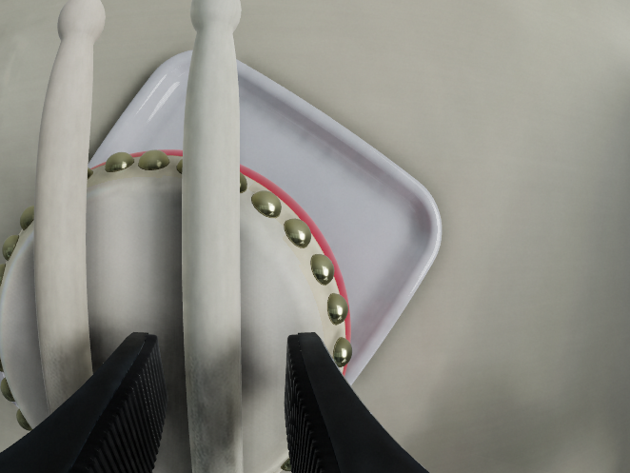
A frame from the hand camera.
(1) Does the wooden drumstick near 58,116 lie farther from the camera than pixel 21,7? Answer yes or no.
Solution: no
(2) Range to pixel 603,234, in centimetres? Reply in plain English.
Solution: From the viewpoint of this photo, pixel 603,234 is 25.4 cm away.
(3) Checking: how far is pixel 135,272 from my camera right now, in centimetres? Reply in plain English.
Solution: Pixel 135,272 sits 9.1 cm from the camera.
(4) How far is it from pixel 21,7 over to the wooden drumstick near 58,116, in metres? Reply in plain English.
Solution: From pixel 21,7 to the wooden drumstick near 58,116 it is 0.236 m.
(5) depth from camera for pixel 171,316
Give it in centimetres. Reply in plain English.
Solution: The distance from the camera to pixel 171,316 is 9.3 cm.
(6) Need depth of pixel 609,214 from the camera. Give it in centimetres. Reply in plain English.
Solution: Seen from the camera, pixel 609,214 lies at a depth of 25.6 cm.
